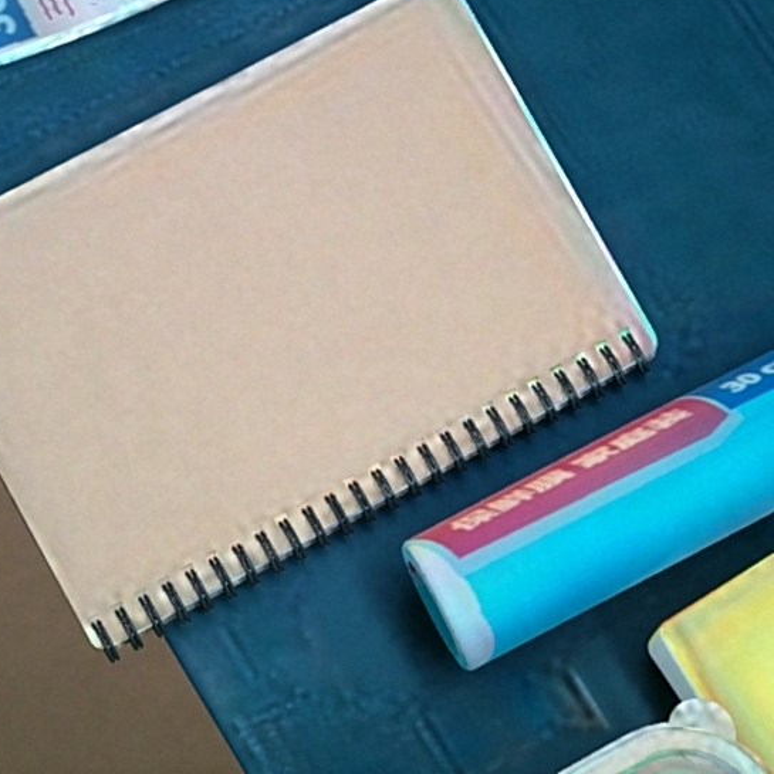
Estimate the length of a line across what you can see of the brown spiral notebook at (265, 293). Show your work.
Physical size ≈ 15.1 cm
Opposite edges: (166, 110), (380, 505)
Size in the image = √((380 - 166)² + (505 - 110)²) = 449 px
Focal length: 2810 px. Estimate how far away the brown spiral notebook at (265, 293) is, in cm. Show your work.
Distance = focal length × physical size / size in the image = 2810 × 15.1 / 449 = 94.5 cm
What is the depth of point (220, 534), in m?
0.901
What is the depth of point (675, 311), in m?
0.925
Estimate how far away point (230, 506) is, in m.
0.903
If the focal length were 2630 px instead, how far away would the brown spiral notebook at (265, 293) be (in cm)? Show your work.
Distance = focal length × physical size / size in the image = 2630 × 15.1 / 449 = 88.4 cm
